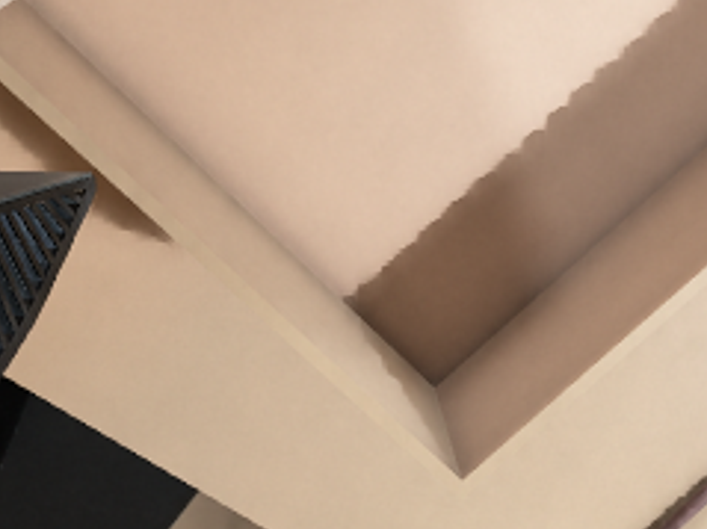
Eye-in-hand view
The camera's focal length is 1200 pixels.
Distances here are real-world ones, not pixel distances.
### Q: distance between point (533, 101) and point (622, 36)?
43 millimeters.

### Tell me how far into the scene point (10, 158) sits, measured from the camera.
574 millimeters.

### If I'm looking through this camera, how far away is point (69, 382)?
613 millimeters.

